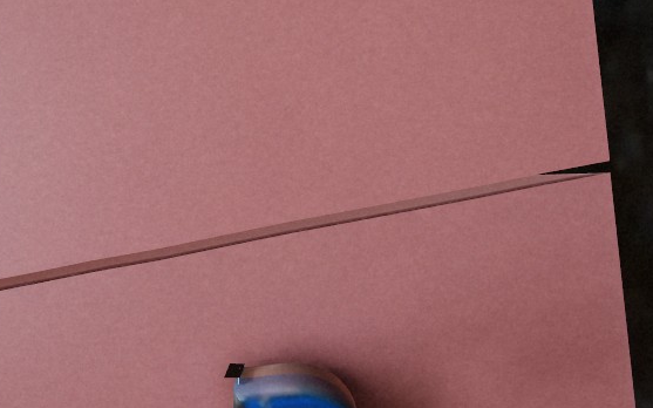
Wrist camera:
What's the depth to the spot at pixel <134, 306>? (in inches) 6.5 inches.
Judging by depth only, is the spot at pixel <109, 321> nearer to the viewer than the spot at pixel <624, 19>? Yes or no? Yes.
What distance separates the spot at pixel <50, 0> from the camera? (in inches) 6.4 inches.
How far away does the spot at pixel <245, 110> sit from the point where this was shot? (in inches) 6.7 inches.
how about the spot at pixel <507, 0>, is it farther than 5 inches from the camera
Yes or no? Yes.
